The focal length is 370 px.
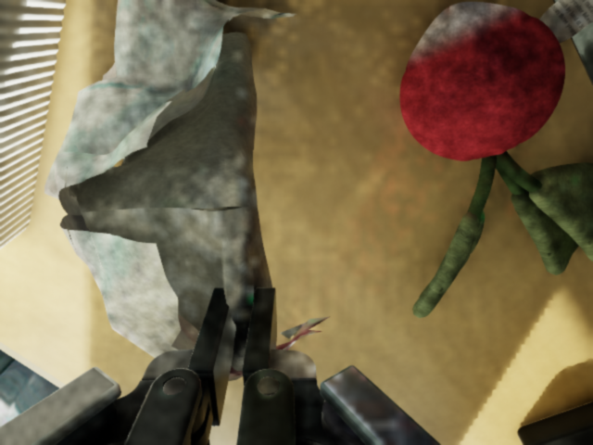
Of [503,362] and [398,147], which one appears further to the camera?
[503,362]

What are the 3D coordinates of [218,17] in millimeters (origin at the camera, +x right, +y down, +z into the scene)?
(-37, -96, 175)

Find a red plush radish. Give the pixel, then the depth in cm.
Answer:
(473, 65), 15.8 cm

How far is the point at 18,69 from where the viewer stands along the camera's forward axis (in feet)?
0.60

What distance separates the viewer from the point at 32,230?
0.26m

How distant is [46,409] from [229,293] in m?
0.05

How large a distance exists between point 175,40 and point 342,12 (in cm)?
9.4

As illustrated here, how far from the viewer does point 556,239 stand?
0.23m

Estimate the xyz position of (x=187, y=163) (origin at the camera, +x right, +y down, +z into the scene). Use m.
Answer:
(-0.039, -0.021, 0.134)

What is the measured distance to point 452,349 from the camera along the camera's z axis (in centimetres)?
31.3

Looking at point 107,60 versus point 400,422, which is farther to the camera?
point 107,60

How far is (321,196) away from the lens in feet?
0.83

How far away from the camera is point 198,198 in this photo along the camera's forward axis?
125mm

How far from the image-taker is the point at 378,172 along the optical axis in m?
0.25

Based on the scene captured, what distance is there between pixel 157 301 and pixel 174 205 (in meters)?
0.04

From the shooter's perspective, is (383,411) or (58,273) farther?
(58,273)

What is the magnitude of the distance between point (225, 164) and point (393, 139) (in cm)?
14.2

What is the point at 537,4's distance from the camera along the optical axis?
8.17 inches
